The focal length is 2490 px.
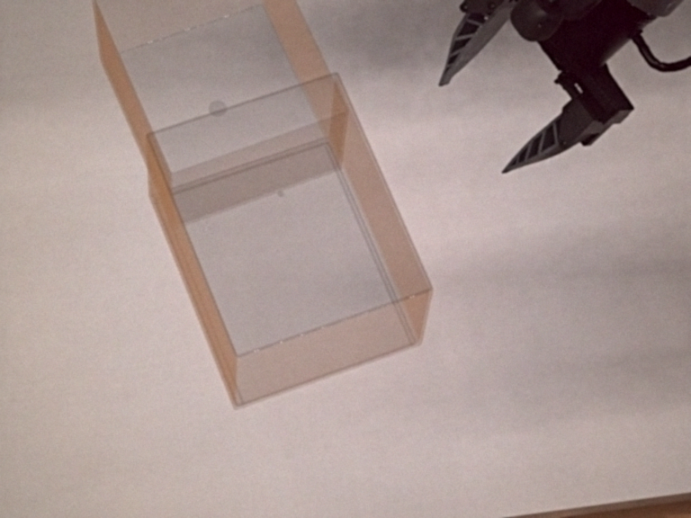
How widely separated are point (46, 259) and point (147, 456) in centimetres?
17.9

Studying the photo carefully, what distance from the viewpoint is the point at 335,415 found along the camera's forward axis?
1.88 m

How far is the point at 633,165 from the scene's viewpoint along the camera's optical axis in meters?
1.98

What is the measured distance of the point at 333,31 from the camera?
6.600ft

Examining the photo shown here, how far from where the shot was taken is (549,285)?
1931 mm

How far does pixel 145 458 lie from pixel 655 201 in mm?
452

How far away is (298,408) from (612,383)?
0.790ft

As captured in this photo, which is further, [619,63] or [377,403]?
[619,63]

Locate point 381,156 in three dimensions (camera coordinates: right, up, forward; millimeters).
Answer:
(28, 81, 1968)

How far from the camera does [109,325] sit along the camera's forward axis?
189.9cm

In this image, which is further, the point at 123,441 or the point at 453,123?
the point at 453,123

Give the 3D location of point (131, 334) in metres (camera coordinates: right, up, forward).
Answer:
(-0.163, -0.057, 1.897)

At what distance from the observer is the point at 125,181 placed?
6.393 ft

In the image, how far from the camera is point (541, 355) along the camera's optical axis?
1.91 m

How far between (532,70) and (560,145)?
0.30m

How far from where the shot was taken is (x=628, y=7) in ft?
5.48
